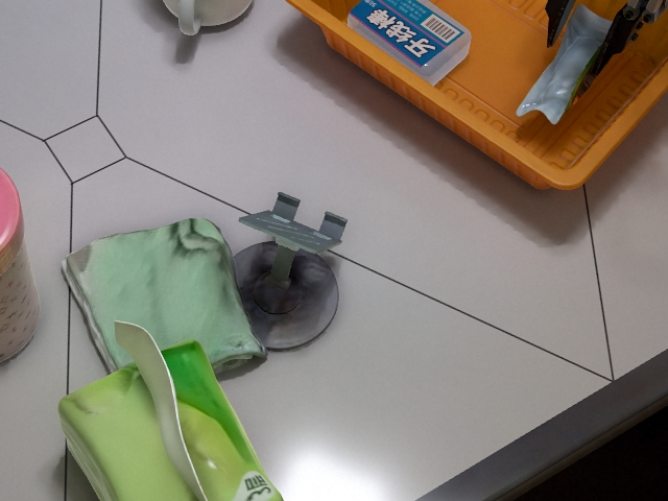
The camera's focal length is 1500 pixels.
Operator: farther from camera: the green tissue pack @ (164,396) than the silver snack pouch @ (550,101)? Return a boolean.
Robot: False
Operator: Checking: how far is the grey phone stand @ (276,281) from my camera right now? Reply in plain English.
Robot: It's roughly 100.5 centimetres from the lens.
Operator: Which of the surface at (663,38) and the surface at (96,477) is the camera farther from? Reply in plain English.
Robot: The surface at (663,38).
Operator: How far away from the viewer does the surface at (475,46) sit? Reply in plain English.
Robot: Looks like 112.6 centimetres.
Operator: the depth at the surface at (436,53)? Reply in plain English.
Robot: The depth is 108.0 centimetres.
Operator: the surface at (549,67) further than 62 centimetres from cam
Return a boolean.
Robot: True
